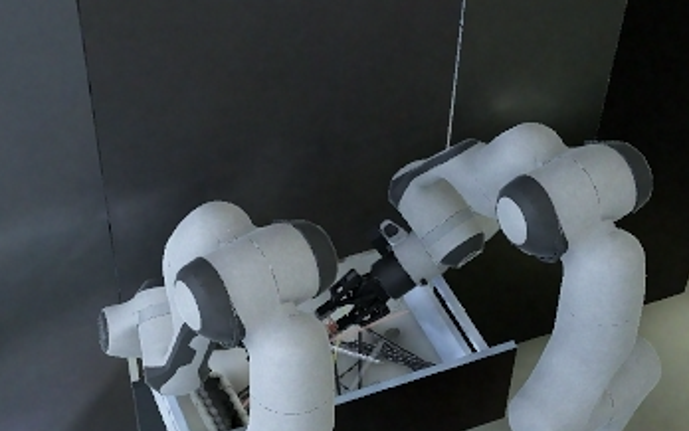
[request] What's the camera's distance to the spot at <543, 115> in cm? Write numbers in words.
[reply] two hundred thirty-eight centimetres
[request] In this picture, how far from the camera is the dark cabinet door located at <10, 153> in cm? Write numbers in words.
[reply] one hundred ninety-five centimetres
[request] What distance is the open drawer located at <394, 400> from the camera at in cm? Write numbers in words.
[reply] two hundred twenty-four centimetres
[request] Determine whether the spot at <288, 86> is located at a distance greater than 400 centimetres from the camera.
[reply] no
